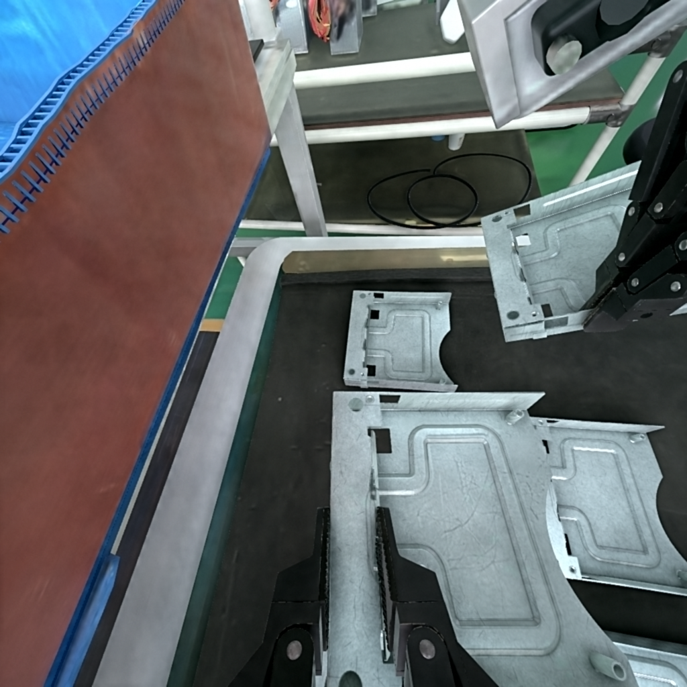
Using the camera on my hand, how far up or down is the silver metal accessory at (398,358) from where I point, in m? Format: JSON Count down as positive.
Answer: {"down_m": -0.011}
How far ahead of the fingertips, along the approach axis, is the silver metal accessory at (398,358), in m? Format: JSON
Answer: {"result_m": 0.207}
